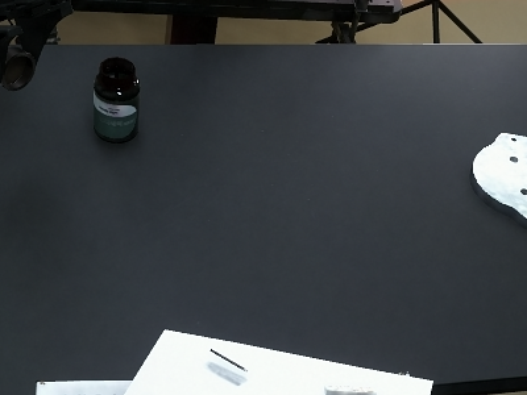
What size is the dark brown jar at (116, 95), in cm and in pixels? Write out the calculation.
Real span: about 12.2 cm
Opposite edges: (116, 56), (116, 143)
Apparent span = 143 - 56 = 87 px
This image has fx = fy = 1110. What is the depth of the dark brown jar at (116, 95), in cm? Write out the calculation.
Distance = focal length * real span / apparent span = 1110 * 12.2 / 87 = 155.7 cm
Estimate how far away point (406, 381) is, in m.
1.198
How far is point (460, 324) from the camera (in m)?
1.484
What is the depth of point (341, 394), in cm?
114.5
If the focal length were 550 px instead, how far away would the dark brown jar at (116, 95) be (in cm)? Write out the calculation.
Distance = focal length * real span / apparent span = 550 * 12.2 / 87 = 77.1 cm
